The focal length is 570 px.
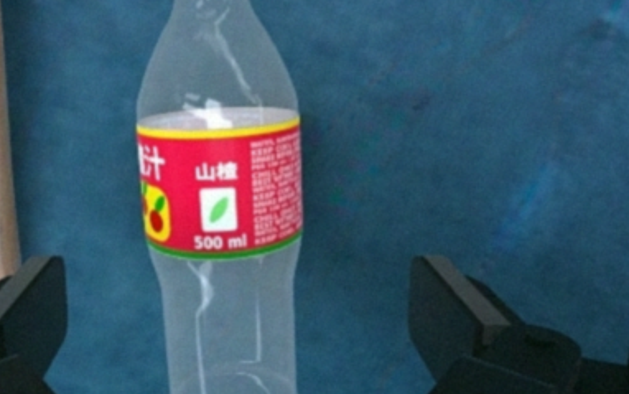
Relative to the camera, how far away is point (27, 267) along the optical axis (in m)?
0.12

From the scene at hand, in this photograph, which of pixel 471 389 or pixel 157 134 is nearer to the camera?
pixel 471 389

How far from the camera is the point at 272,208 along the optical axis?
0.20 m

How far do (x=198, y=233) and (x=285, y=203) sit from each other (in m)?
0.03

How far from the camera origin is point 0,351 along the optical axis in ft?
0.33

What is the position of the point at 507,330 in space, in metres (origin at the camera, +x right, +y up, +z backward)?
(0.033, -0.023, -0.107)

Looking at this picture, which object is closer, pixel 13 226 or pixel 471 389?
pixel 471 389

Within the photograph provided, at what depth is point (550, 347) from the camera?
0.333 feet

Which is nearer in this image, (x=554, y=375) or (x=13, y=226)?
(x=554, y=375)

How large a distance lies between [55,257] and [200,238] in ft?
0.23

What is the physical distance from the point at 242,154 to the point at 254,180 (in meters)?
0.01

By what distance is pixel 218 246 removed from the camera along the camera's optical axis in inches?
7.79

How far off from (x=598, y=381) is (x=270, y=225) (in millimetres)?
120

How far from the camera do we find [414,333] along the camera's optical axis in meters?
0.15

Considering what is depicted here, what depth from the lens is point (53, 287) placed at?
12.6 cm

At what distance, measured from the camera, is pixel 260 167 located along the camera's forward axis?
196mm

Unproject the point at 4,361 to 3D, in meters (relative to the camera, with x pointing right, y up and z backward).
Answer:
(-0.044, -0.023, -0.077)

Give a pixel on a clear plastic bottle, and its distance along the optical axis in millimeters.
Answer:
[201,154], 189 millimeters
